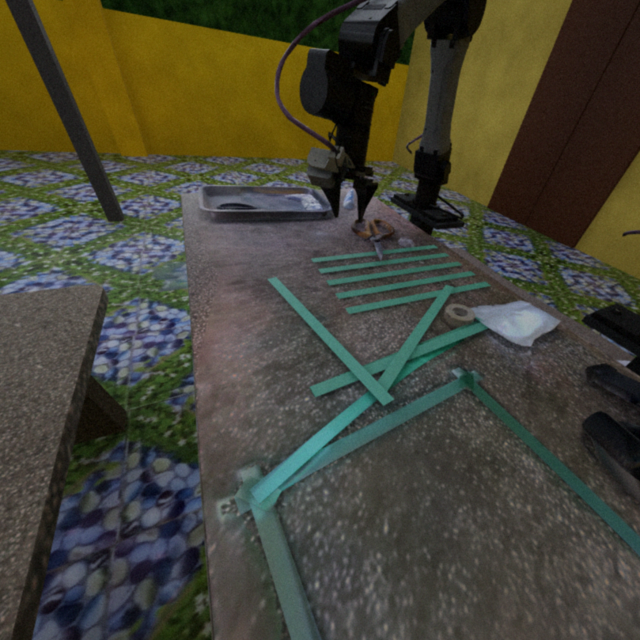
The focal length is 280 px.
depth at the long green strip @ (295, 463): 240 millimetres
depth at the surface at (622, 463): 217 millimetres
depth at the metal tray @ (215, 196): 776 millimetres
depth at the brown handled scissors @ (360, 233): 627 millimetres
